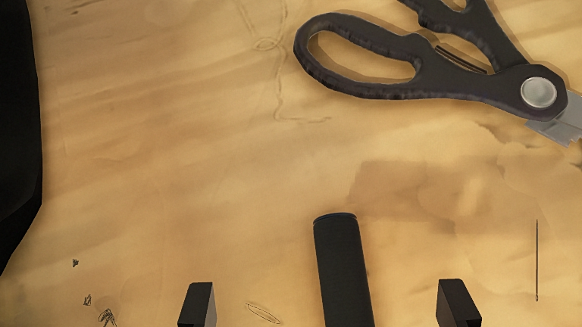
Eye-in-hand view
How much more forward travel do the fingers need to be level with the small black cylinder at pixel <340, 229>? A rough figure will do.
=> 0.06 m
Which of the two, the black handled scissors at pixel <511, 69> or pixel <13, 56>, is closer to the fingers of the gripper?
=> The black handled scissors
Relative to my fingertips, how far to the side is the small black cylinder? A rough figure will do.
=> Right by 0.01 m
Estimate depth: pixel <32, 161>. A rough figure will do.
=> 0.27 m
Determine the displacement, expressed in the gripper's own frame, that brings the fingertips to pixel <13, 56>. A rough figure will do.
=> Left by 0.16 m, then up by 0.04 m, then forward by 0.15 m
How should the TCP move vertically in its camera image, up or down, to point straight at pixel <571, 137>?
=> Up
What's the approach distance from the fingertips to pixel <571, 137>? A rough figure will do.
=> 0.10 m
